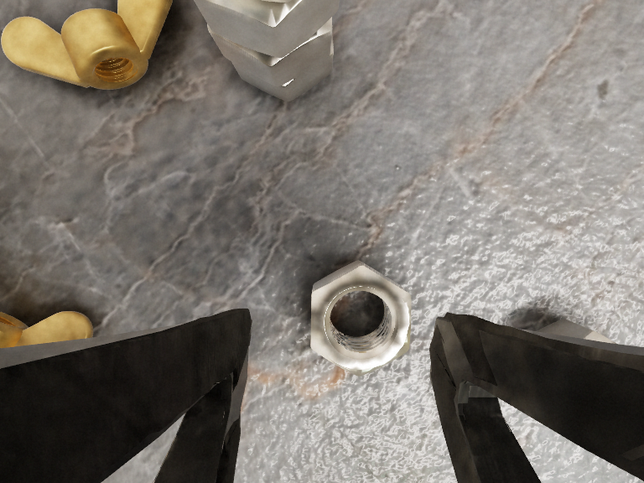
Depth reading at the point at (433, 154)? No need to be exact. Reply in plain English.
From the lens, the point at (433, 154) is about 4 in away.
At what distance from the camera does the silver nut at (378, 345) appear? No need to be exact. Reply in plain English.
From the lens, the silver nut at (378, 345) is about 3 in away.
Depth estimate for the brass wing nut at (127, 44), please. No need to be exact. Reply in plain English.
In this image, the depth of the brass wing nut at (127, 44) is roughly 3 in.
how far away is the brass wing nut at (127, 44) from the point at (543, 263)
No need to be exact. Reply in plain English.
The segment joining the point at (543, 263) and the brass wing nut at (127, 44) has a length of 5 in.
